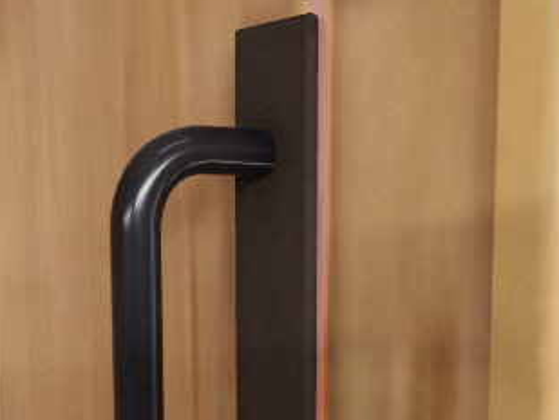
For the point at 241,247 and the point at 416,102, how much farther from the camera is the first in inches? Reply in plain English.
With the point at 416,102 set to zero depth, the point at 241,247 sits at 1.8 inches.
What's the camera depth reading for the point at 482,352 in inches? Reply in plain English.
Looking through the camera, the point at 482,352 is about 5.7 inches away.
How far into the scene is the point at 208,212, counting from the camera in inches? Reply in plain English.
The scene depth at the point at 208,212 is 9.1 inches.
Which of the two, the point at 301,353 or the point at 0,0, is further from the camera? Reply in plain English.
Of the point at 301,353 and the point at 0,0, the one with the larger depth is the point at 0,0.
What's the distance to the point at 331,78 from the camera position in inches? Reply in plain English.
From where the picture was taken, the point at 331,78 is about 7.2 inches away.
